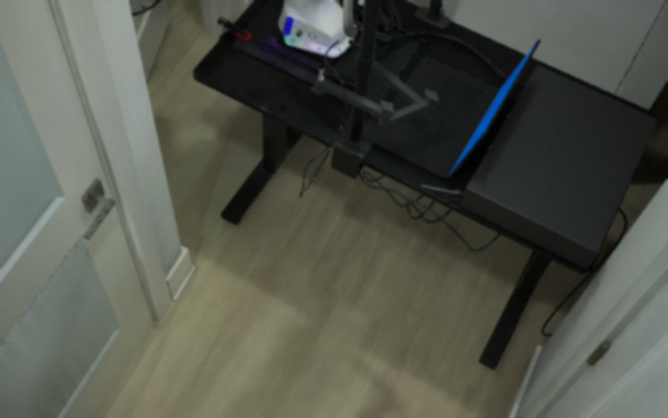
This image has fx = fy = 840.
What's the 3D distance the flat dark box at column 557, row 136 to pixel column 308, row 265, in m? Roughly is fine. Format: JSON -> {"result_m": 1.1}
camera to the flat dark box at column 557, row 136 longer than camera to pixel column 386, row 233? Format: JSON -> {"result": false}
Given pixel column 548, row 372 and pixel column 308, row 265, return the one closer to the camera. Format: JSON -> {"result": "pixel column 548, row 372"}
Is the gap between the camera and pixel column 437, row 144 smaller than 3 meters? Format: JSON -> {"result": true}
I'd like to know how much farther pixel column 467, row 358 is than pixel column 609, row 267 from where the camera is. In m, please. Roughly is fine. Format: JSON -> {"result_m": 0.8}
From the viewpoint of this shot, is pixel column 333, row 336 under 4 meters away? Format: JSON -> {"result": true}
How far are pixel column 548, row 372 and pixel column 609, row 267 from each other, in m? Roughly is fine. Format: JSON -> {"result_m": 0.4}
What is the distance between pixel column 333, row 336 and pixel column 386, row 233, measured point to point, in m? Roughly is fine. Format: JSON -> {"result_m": 0.4}
